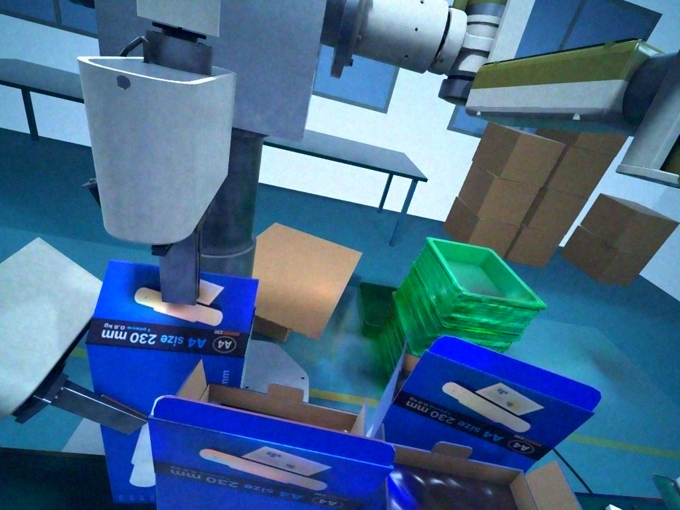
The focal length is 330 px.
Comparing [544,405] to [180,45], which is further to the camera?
[544,405]

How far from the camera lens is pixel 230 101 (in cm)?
24.9

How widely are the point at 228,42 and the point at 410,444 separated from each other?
1.647 ft

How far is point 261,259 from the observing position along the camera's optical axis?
5.703ft

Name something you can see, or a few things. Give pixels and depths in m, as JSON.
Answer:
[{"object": "blue carton", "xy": [228, 453], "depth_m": 0.178}]

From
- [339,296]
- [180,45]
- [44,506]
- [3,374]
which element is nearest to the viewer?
[180,45]

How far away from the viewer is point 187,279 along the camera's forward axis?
0.267 meters

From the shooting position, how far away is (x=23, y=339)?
264 millimetres

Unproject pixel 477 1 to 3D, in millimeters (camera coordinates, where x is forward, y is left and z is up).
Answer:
(465, -193, 355)

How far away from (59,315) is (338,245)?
181.1 centimetres

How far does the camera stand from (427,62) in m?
0.483

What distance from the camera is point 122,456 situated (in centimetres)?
35.3

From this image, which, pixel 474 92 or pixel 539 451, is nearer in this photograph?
pixel 539 451

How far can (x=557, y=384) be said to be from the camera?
0.779ft

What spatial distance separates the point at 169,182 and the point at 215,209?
1.319ft

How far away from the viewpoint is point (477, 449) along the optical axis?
0.286 metres

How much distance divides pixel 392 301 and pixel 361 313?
9.66 inches

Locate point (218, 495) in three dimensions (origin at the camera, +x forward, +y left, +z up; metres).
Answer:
(0.211, 0.078, -0.154)
